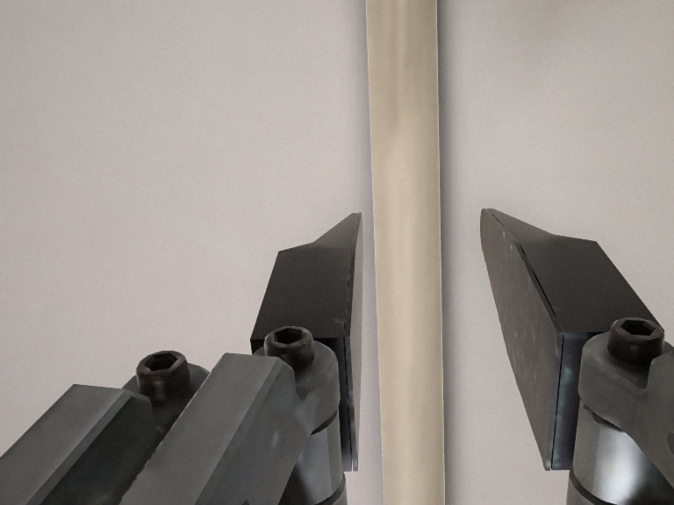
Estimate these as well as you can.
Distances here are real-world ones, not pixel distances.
As the crow flies, pixel column 498, row 248 to pixel column 344, row 326 is 4.3 cm.
Pixel column 379, row 237 has a depth from the camera of 15.5 cm.
From the lens, pixel column 280, row 468 is about 6.0 cm away.
Looking at pixel column 256, row 327 and pixel column 498, row 248, the one further back is pixel column 498, row 248.
Ranking pixel column 344, row 326 and pixel column 324, row 249 by depth, the farther comes out as pixel column 324, row 249.
Looking through the camera, pixel column 354, row 411 is about 8.4 cm away.
Straight-line distance, pixel column 354, row 411 to pixel column 280, row 468: 2.5 cm.
distance from pixel column 324, row 249 to pixel column 379, row 237 is roughly 5.5 cm
